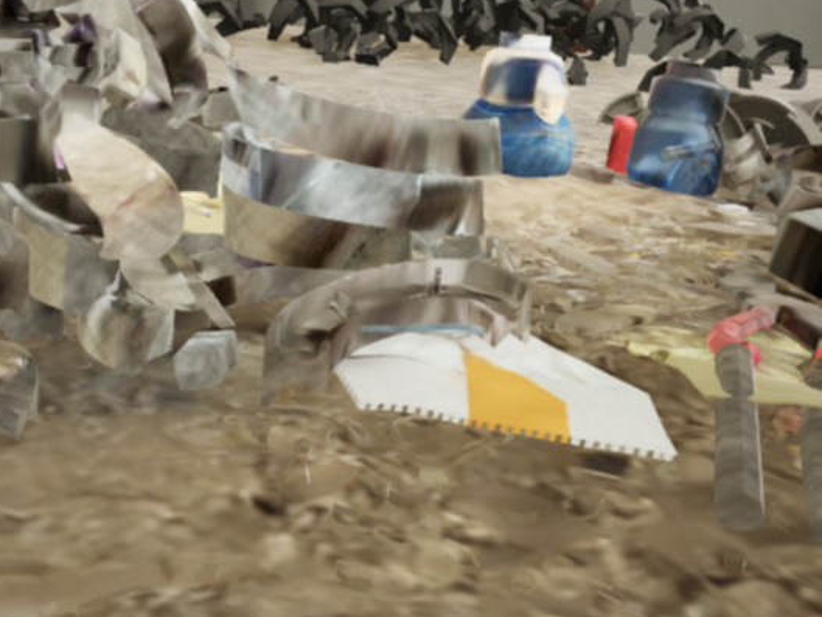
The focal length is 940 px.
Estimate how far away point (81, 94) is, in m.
0.39
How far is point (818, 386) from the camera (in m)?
0.35
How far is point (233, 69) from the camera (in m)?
0.45
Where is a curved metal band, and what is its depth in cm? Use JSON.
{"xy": [264, 176], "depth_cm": 43.6}
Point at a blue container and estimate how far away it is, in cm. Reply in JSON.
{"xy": [532, 104], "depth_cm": 77.6}
